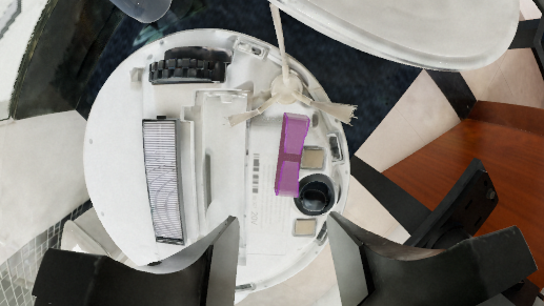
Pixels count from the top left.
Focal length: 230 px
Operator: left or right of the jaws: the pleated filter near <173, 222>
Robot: With the gripper as reference, the pleated filter sits to the left.
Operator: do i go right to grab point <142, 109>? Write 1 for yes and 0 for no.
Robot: 0
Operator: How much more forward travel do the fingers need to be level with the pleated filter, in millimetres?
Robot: In the pointing direction, the distance still to close between the jaws and the pleated filter is 57 mm.
